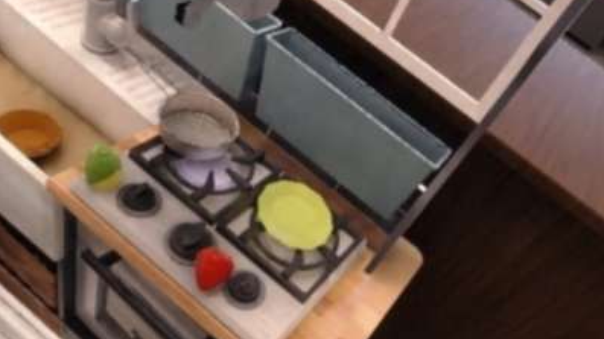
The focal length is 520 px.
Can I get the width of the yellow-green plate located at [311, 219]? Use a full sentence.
To grasp the yellow-green plate located at [311, 219], the gripper must open about 9.5 cm.

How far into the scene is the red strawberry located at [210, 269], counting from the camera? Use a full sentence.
In this image, the depth of the red strawberry located at [210, 269] is roughly 53.4 cm.

